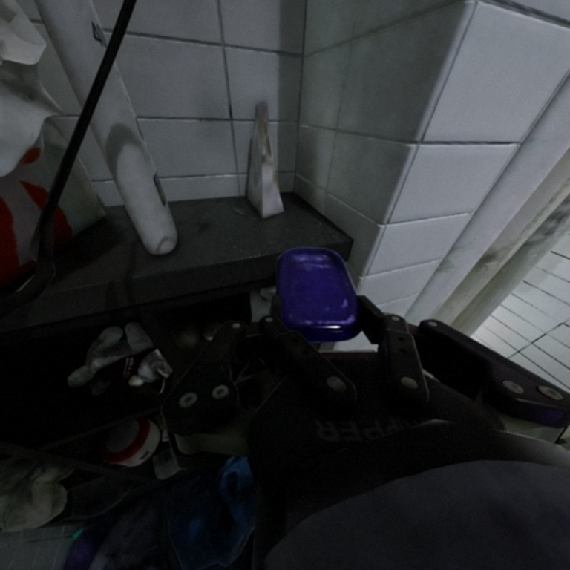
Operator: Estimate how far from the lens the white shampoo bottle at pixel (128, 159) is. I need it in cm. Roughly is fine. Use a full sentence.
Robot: The camera is separated from the white shampoo bottle at pixel (128, 159) by 16 centimetres.
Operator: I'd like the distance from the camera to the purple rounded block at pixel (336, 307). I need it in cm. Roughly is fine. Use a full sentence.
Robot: The purple rounded block at pixel (336, 307) sits 15 centimetres from the camera.
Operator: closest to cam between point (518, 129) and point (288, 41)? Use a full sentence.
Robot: Point (518, 129) and point (288, 41) differ in depth, and the closer of them is point (518, 129).
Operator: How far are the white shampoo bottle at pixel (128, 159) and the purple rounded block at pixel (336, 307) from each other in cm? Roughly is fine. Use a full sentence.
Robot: The white shampoo bottle at pixel (128, 159) and the purple rounded block at pixel (336, 307) sit about 21 centimetres from each other.
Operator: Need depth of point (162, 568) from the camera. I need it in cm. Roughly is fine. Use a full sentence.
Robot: Looking through the camera, point (162, 568) is about 59 centimetres away.
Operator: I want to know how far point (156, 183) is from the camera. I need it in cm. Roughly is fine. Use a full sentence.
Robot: The camera depth at point (156, 183) is 19 centimetres.
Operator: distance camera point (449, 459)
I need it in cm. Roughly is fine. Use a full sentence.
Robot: In this image, the depth of point (449, 459) is roughly 3 centimetres.
